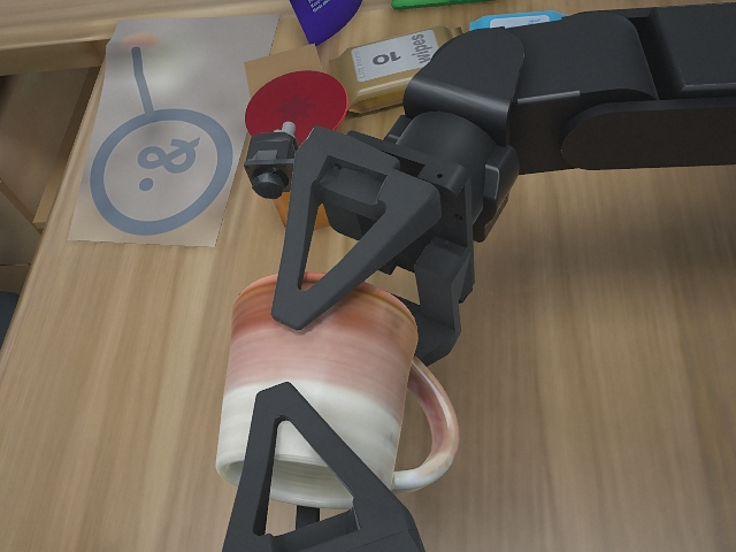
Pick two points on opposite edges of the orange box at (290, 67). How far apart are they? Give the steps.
True span ~ 6.7 cm
Edges: (247, 80), (318, 59)
Span in the image = sqrt((318 - 247)**2 + (80 - 59)**2) = 74 px
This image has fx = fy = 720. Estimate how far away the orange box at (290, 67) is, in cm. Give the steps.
Depth = focal length * true span / span in the image = 720 * 6.7 / 74 = 65.2 cm
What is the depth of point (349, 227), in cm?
36.4
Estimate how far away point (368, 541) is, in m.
0.229
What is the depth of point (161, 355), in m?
0.620
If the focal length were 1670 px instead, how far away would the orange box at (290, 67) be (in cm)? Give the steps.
Depth = focal length * true span / span in the image = 1670 * 6.7 / 74 = 151.2 cm
